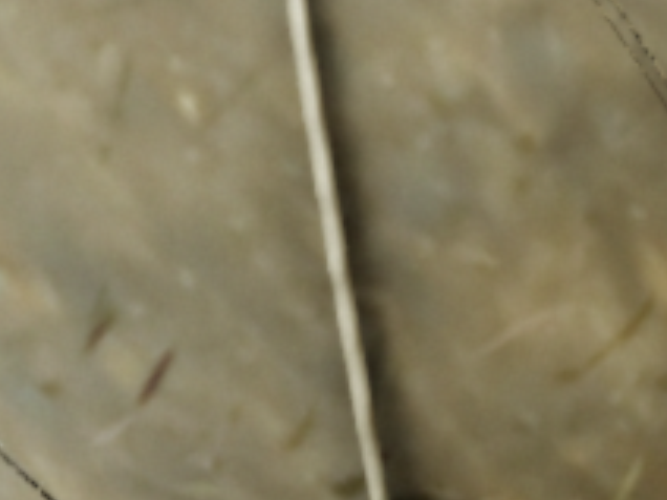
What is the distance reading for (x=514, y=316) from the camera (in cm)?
14.8

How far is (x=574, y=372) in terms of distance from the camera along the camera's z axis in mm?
152

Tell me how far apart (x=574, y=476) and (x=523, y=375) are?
2.9 cm

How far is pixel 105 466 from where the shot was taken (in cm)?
16.0

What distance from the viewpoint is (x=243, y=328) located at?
149 mm

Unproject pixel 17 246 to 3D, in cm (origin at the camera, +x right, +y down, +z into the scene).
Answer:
(-6.1, -0.1, 14.5)

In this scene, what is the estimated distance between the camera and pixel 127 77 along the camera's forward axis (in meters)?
0.134

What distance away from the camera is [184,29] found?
13.2 cm

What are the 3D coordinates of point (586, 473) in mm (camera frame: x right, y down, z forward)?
(55, 48, 160)

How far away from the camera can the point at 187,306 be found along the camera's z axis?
0.148m

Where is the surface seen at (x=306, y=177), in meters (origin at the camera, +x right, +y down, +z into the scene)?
(-0.005, -0.013, 0.140)

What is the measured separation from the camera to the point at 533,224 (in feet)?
0.466

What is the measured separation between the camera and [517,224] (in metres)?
0.142

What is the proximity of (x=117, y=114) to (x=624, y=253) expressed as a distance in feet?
0.318
